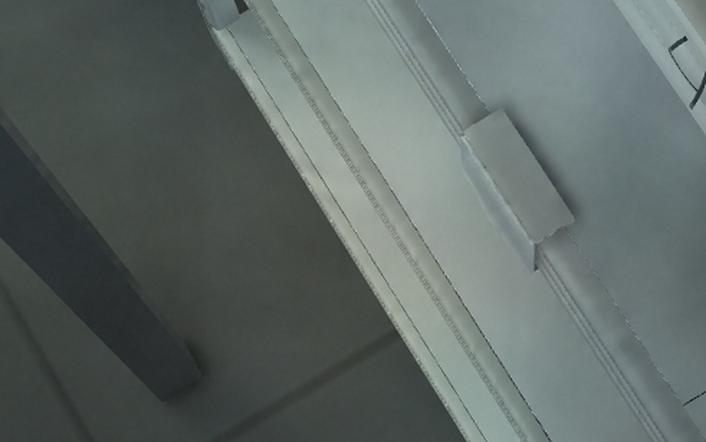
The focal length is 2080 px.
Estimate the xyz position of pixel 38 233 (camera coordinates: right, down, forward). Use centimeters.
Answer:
(-23.5, 1.0, 155.2)

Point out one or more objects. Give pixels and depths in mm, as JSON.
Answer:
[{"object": "light grey clip", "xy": [509, 186], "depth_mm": 917}]

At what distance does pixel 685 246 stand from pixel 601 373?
59.9cm

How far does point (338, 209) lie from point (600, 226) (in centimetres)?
122.0

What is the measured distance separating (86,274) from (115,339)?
0.221 m

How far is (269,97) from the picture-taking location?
2165mm

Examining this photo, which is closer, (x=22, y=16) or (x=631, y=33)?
(x=631, y=33)

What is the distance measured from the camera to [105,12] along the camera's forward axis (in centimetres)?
234.1

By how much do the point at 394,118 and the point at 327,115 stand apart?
5.1cm

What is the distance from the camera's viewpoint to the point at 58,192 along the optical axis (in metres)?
1.531

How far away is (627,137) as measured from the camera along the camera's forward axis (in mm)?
925

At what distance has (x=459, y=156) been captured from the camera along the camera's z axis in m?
1.549

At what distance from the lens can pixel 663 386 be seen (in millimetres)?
896

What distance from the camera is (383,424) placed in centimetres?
220.2

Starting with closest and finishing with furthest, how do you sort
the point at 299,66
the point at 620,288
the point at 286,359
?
the point at 620,288, the point at 299,66, the point at 286,359

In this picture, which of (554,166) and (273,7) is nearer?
(554,166)

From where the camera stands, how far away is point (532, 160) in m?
0.919

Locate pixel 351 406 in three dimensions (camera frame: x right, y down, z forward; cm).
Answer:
(-0.2, 19.7, 220.9)
